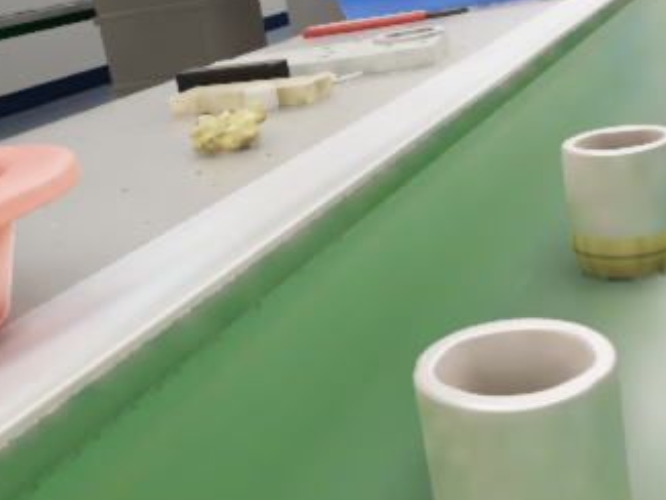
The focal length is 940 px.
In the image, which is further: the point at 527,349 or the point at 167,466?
the point at 167,466

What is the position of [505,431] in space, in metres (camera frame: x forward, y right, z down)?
(0.112, 0.020, 0.021)

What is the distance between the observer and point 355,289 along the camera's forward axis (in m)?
0.245

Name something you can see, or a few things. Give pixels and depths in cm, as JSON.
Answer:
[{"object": "yellow sponge scrap", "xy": [222, 126], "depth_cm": 38.0}, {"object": "block", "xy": [210, 85], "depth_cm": 51.1}, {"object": "sleeve", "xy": [642, 173], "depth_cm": 21.0}, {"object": "cutters", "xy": [335, 27], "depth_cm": 76.3}]

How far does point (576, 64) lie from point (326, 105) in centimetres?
15.5

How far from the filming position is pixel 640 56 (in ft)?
1.663

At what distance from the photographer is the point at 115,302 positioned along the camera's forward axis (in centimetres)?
22.4

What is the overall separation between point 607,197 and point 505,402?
114mm

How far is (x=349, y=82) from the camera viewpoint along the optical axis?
19.83 inches

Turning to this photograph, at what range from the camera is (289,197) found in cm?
29.1

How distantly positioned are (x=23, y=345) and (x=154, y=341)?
0.029 metres

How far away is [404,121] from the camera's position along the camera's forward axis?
1.226 feet

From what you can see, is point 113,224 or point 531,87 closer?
point 113,224

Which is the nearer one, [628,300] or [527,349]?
[527,349]

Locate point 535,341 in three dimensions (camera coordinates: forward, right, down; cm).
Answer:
(13.1, 2.8, 1.3)

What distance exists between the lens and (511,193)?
0.998ft

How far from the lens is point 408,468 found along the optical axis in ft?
0.526

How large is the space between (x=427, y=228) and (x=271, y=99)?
189 mm
